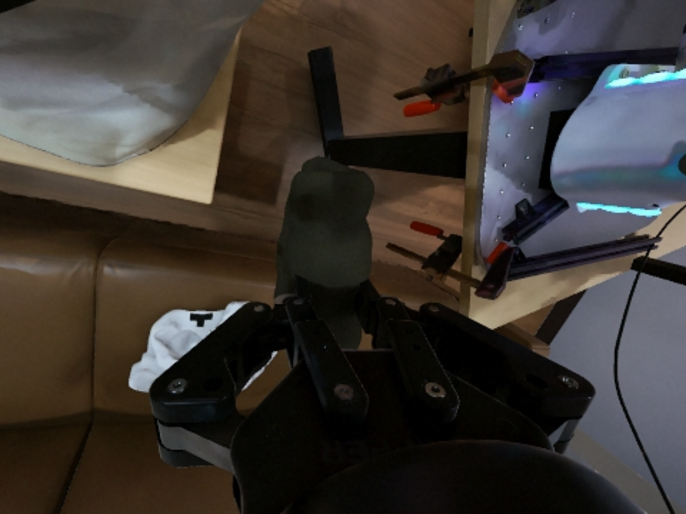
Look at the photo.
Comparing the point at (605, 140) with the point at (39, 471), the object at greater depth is the point at (39, 471).
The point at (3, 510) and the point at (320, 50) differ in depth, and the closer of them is the point at (3, 510).
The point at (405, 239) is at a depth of 1448 mm.
